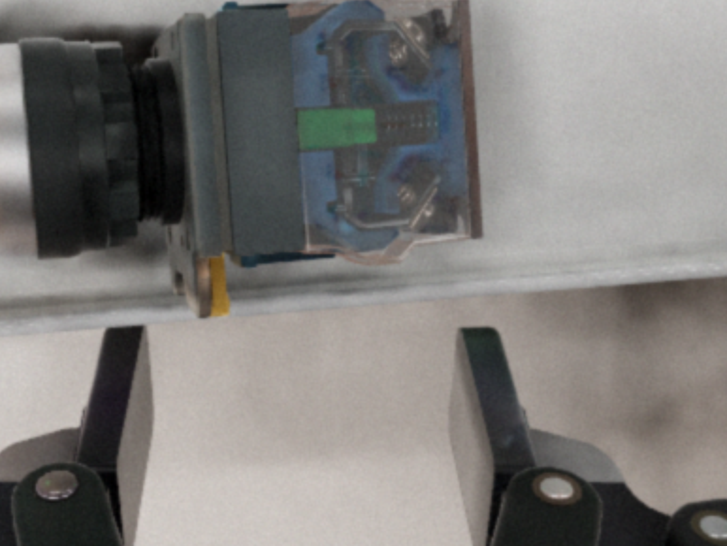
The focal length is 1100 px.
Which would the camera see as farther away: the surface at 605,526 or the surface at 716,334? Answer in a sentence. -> I think the surface at 716,334.
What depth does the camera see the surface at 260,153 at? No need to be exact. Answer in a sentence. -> I'd say 14 cm.
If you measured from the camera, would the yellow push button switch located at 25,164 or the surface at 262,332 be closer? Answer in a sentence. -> The yellow push button switch located at 25,164 is closer to the camera.
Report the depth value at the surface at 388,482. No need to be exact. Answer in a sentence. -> I'd say 26 cm.
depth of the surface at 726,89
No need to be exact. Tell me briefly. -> 19 cm from the camera.
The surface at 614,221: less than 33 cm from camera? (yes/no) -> yes
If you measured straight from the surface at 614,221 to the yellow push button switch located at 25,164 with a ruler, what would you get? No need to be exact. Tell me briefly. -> About 10 cm.
